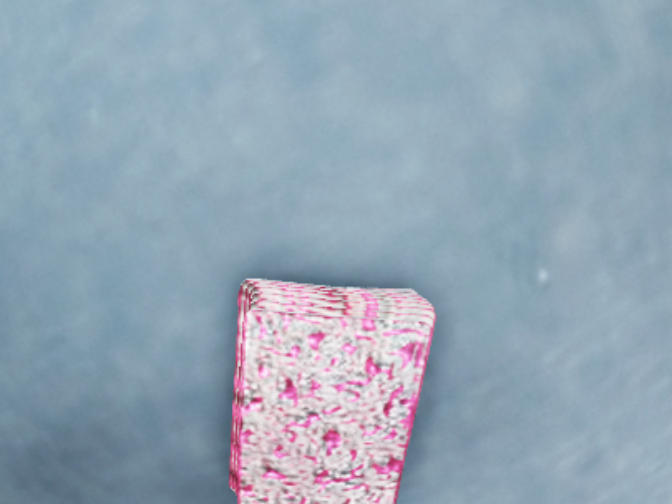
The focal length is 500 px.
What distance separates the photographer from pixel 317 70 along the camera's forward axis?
0.148 metres

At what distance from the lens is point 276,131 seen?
15.2cm

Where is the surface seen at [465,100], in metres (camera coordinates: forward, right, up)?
(0.153, 0.042, 0.048)

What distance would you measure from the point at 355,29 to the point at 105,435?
0.178 metres

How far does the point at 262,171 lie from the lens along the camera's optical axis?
155mm

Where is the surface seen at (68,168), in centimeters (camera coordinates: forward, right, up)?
(15.1, -9.0, 2.7)

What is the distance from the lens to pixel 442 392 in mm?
181

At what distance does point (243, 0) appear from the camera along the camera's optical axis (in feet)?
0.462

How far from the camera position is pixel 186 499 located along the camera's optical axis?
0.189m

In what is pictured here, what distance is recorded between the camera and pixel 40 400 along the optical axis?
0.173m

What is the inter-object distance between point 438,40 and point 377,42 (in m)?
0.020

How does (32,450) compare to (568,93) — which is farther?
(32,450)

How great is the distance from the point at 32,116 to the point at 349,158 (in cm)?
10.9

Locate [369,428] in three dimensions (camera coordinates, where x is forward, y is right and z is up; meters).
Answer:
(0.165, 0.012, -0.061)

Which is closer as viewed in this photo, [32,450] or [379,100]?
[379,100]

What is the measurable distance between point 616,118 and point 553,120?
27mm

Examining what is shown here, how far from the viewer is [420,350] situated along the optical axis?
0.158m

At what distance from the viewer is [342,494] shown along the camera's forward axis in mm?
173

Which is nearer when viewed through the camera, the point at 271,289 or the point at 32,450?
the point at 271,289

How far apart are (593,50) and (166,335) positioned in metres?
0.181

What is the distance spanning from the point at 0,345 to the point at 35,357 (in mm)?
17
